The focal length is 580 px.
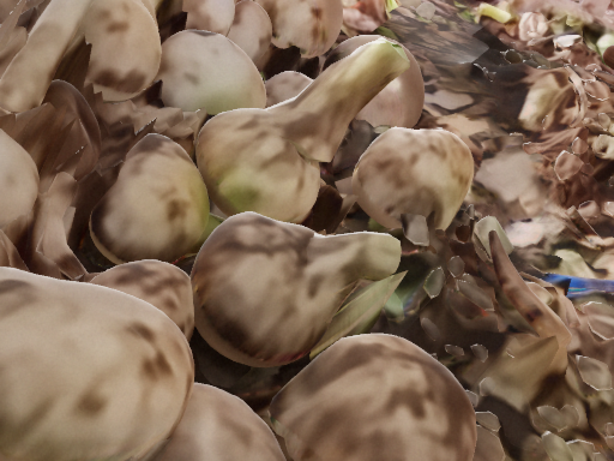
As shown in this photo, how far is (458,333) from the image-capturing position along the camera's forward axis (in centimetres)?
24.0

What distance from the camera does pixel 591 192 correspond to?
12.46 inches

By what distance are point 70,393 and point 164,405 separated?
19 millimetres

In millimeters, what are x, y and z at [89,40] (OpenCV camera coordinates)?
(-76, -66, 200)

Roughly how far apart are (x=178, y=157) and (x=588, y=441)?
181mm

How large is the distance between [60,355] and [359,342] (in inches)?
2.96

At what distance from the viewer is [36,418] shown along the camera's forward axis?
3.81 inches

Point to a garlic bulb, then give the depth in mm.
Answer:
[264,270], 164 mm

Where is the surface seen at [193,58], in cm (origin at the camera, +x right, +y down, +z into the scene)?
(-4.8, -7.2, 24.2)

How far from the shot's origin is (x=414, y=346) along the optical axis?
0.15 metres

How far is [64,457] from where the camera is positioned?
100 mm

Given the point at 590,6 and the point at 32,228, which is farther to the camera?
the point at 590,6

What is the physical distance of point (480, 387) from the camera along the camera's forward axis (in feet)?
0.73

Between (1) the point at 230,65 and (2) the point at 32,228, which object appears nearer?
(2) the point at 32,228

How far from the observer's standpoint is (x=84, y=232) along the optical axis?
0.668 feet

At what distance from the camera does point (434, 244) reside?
242 mm

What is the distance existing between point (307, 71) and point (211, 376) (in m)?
0.21

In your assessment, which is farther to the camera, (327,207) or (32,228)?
(327,207)
